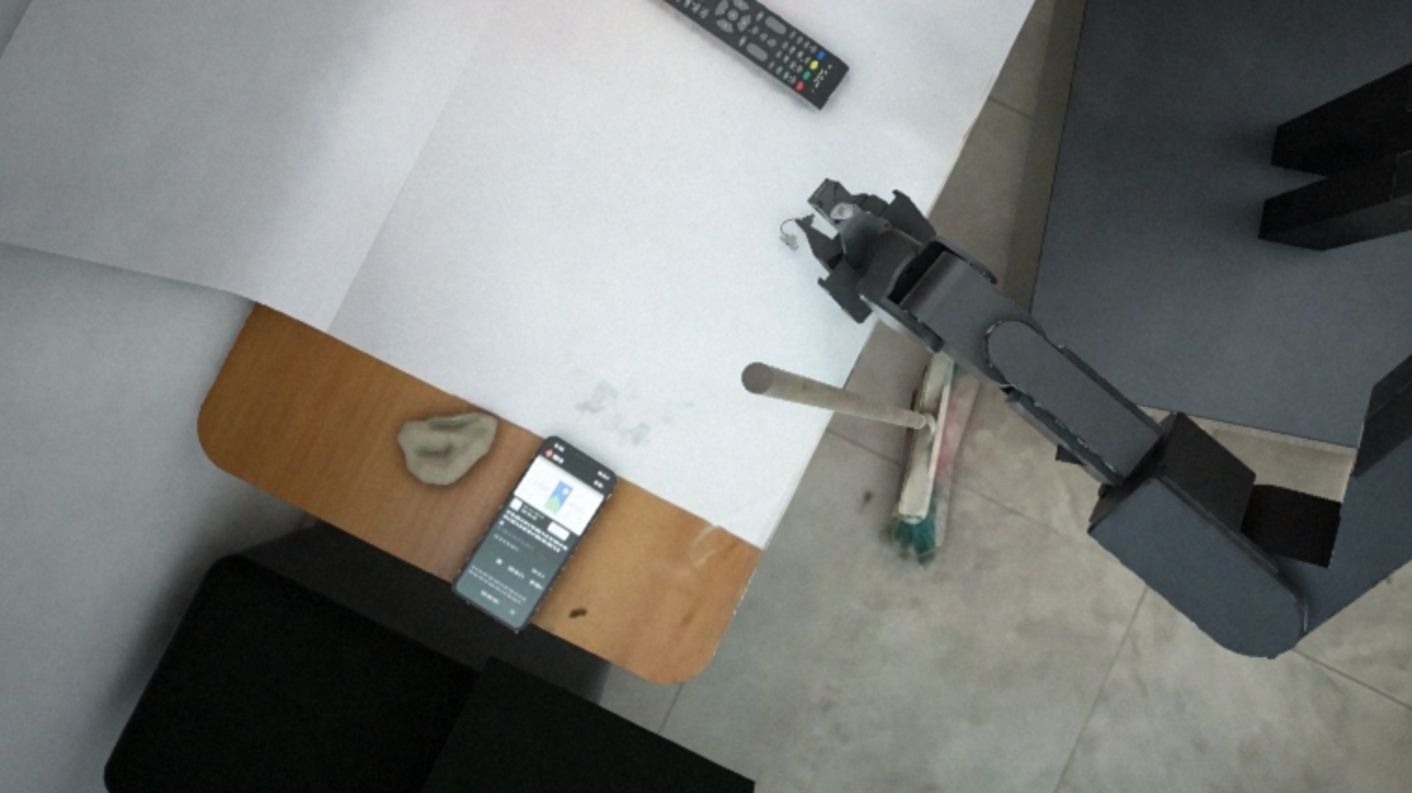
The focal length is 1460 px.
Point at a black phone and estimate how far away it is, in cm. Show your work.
Pixel: (496, 589)
Opposite edges: (484, 612), (585, 453)
Span in the image = sqrt((585 - 484)^2 + (612 - 453)^2) = 188 px
Real span: about 16.1 cm
Distance = focal length * real span / span in the image = 1460 * 16.1 / 188 = 125.0 cm
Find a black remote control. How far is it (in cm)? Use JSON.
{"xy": [790, 65], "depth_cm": 129.0}
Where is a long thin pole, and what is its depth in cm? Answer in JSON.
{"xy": [946, 420], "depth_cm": 198.1}
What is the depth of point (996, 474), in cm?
202.5
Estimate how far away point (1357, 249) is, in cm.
180.9
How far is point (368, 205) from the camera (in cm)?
128.4
